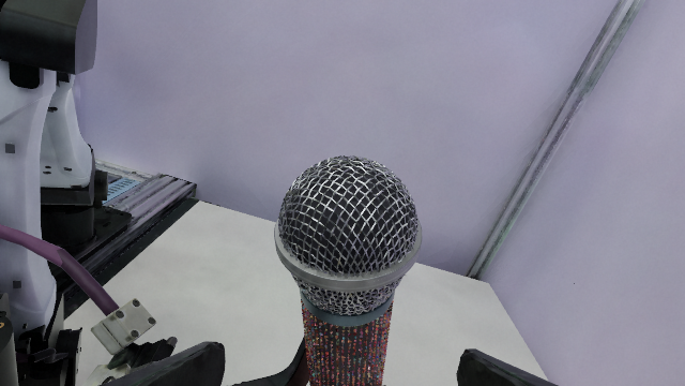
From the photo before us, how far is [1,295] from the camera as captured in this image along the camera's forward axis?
17.8 cm

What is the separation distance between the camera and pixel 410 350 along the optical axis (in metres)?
0.499

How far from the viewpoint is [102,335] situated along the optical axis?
156mm

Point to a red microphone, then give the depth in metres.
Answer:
[323,222], 0.092 metres

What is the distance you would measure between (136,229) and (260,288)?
0.817 ft

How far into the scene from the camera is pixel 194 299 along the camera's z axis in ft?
1.517

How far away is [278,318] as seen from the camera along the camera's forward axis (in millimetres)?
477

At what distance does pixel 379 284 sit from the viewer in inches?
3.75

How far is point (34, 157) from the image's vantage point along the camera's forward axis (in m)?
0.200

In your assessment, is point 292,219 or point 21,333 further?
point 21,333

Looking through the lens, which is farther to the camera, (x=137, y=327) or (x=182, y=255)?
(x=182, y=255)

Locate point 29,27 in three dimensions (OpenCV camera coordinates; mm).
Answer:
(-159, -84, 162)

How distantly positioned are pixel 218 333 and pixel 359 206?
1.363 feet

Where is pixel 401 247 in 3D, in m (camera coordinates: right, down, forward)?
(0.018, 0.016, 0.096)

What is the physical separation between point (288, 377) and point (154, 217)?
0.572 m

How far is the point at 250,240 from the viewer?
24.93 inches

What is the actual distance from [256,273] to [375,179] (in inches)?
19.70

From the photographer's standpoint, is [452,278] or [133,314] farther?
[452,278]
